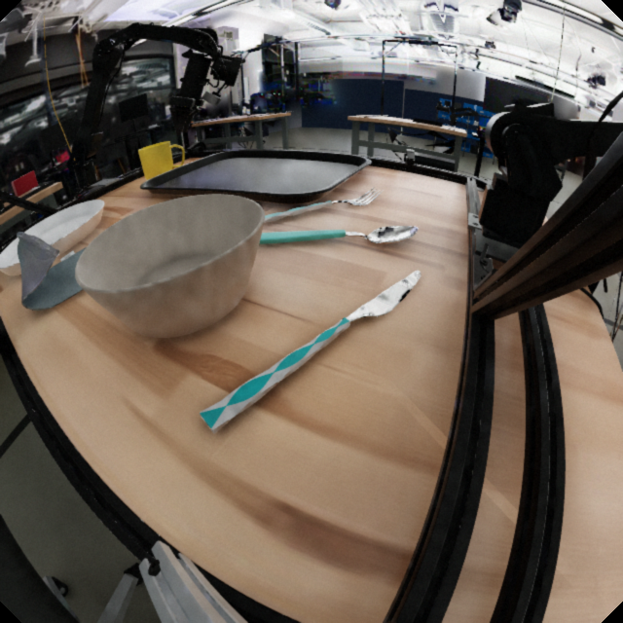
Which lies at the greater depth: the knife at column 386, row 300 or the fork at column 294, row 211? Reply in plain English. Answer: The fork is more distant.
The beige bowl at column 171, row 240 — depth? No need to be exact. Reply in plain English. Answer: 11 inches.
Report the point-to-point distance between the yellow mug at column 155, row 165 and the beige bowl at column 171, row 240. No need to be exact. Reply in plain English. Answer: Roughly 19 inches in a straight line.
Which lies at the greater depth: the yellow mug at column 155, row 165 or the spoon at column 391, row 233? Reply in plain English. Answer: The yellow mug sits farther back.
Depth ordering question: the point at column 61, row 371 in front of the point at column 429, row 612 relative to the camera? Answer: No
